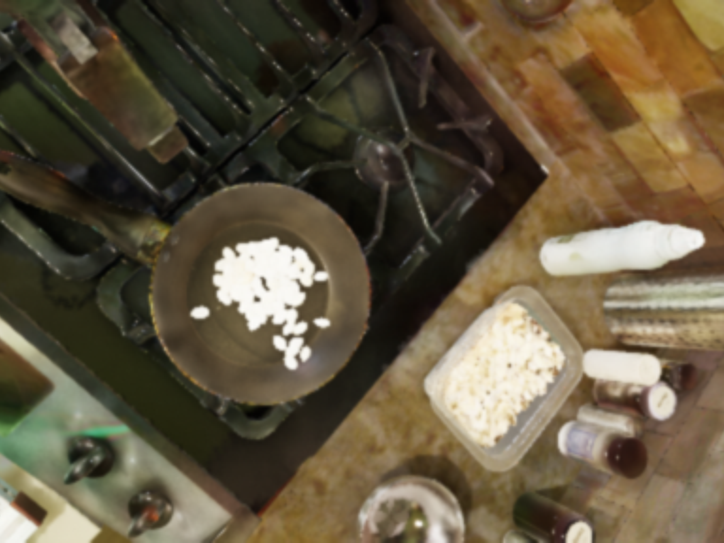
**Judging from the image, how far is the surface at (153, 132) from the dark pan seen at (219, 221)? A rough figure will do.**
I get 9 inches.

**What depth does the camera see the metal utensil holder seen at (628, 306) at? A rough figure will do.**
Maybe 28 inches.

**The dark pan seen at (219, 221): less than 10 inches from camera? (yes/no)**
No

